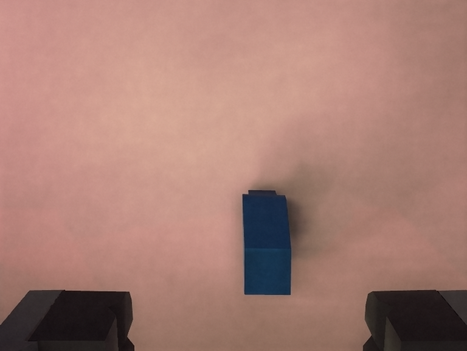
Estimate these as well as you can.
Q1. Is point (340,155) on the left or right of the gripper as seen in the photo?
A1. Relative to the gripper, point (340,155) is on the right.

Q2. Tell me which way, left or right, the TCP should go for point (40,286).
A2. Measured against the claw, point (40,286) lies left.

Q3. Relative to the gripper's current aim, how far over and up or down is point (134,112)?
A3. Depth aside, aligning with point (134,112) needs a move of 1 in left and 1 in up.

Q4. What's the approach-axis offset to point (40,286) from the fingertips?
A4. Along the gripper's pointing direction, point (40,286) lies ahead of the fingertips by 2 in.

